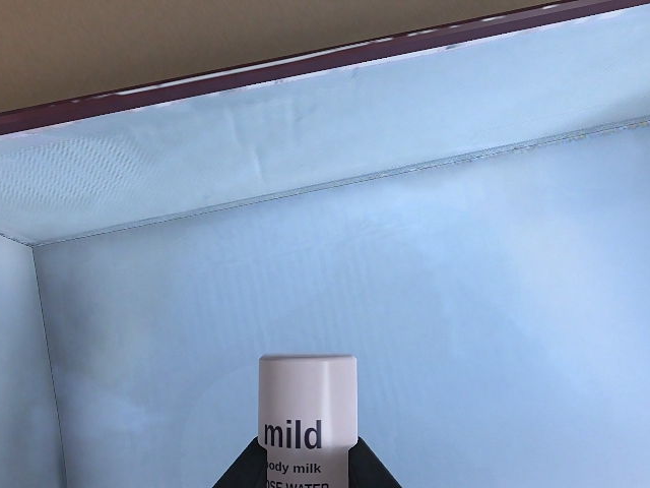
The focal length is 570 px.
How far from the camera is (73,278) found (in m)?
0.217

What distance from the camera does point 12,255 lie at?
7.96 inches

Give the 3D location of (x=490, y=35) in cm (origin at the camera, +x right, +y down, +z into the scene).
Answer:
(3.9, -5.0, 13.6)

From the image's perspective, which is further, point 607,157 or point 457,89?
point 607,157

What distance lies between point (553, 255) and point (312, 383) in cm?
15.4

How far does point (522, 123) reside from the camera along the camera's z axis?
0.205m

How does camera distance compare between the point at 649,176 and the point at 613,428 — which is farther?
the point at 649,176

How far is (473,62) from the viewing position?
5.85 inches

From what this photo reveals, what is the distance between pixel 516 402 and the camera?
213mm

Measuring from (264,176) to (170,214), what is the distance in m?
0.044

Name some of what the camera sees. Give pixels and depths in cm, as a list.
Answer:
- pink lotion tube (288,390): 10.4 cm

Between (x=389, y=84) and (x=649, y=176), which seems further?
(x=649, y=176)

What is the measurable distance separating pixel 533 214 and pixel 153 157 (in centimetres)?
14.9

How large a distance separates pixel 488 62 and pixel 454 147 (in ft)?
0.213

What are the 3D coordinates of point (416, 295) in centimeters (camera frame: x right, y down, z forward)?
(3.5, 2.0, 22.0)

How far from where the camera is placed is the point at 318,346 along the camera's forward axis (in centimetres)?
21.5

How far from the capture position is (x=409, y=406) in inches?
8.34

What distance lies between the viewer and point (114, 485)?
0.203 m
